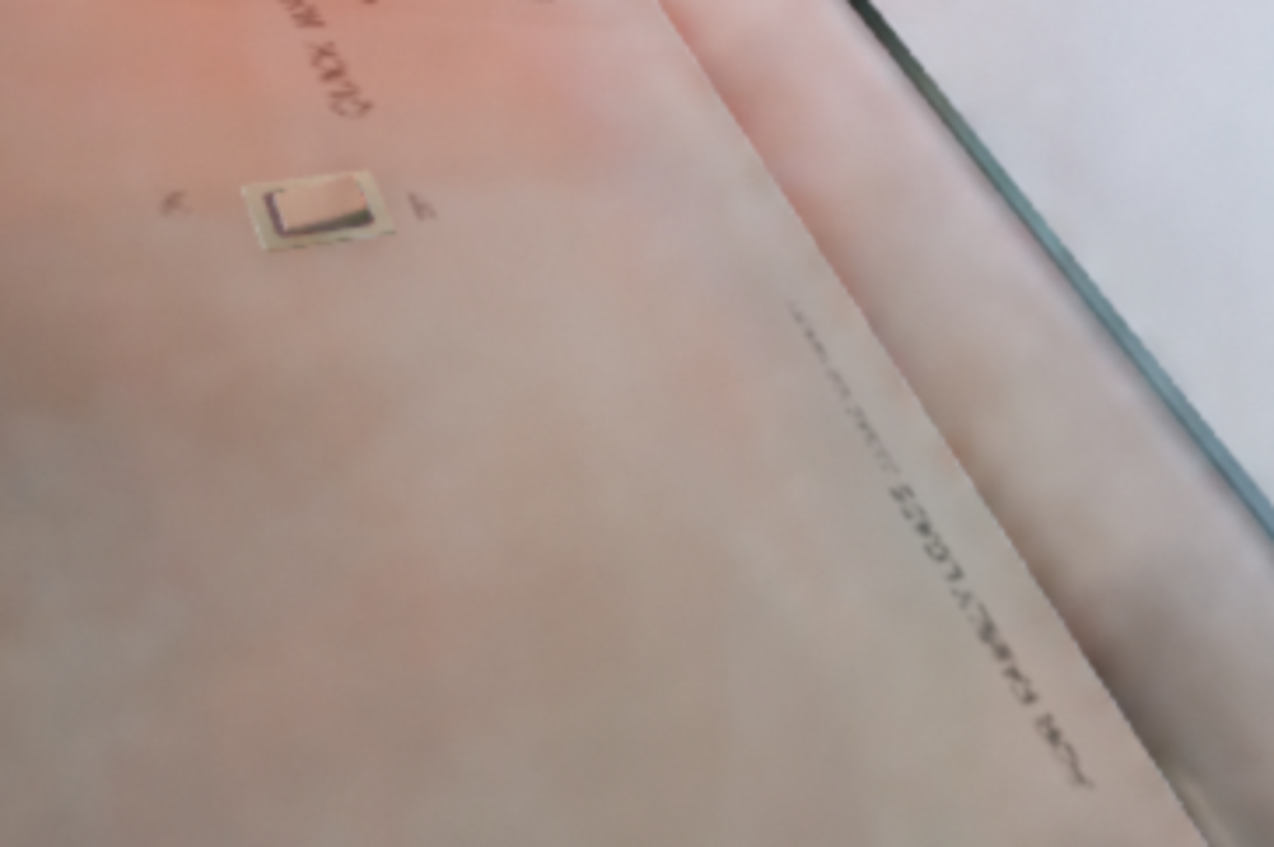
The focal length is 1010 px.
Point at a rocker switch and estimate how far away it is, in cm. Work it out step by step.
Pixel: (316, 211)
Endpoints: (276, 210), (363, 198)
Size in the image = √((363 - 276)² + (210 - 198)²) = 88 px
Actual size ≈ 1.4 cm
Distance = focal length · actual size / size in the image = 1010 · 1.4 / 88 = 16.1 cm
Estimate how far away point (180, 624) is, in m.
0.129
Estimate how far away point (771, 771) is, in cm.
13.9
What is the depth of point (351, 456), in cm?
14.7
